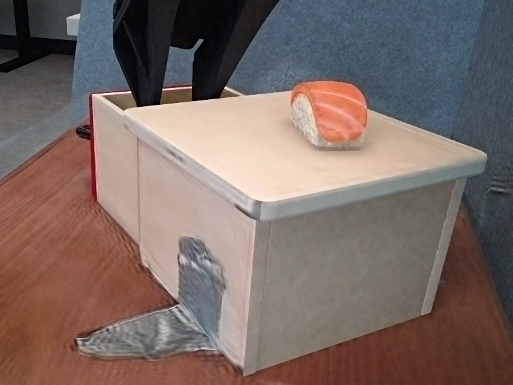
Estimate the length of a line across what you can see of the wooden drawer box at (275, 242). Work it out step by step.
Real size ≈ 18.3 cm
Opposite edges: (138, 212), (440, 278)
Size in the image = √((440 - 138)² + (278 - 212)²) = 309 px
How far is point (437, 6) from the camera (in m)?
0.699
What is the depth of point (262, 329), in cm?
29.5
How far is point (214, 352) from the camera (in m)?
0.320
